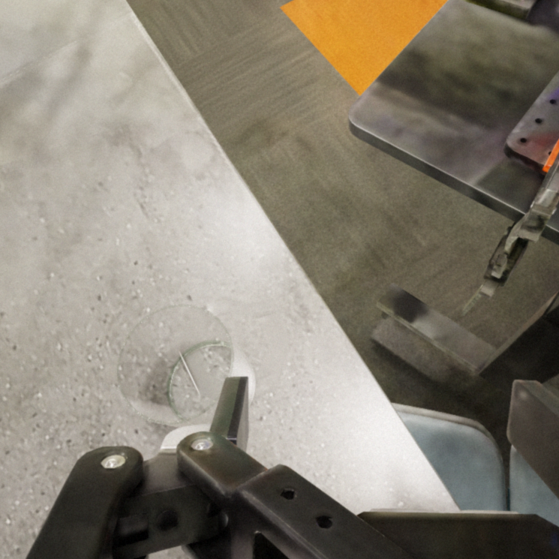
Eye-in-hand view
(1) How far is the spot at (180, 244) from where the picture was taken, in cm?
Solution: Depth: 45.4 centimeters.
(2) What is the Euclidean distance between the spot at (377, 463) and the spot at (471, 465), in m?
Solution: approx 0.383 meters
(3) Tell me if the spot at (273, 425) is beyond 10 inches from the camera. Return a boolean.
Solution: True
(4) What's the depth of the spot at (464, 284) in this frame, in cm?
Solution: Estimated at 139.8 centimeters.
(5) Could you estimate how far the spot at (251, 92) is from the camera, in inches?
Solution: It's about 71.6 inches away.
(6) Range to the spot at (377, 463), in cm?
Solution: Around 35.4 centimeters.
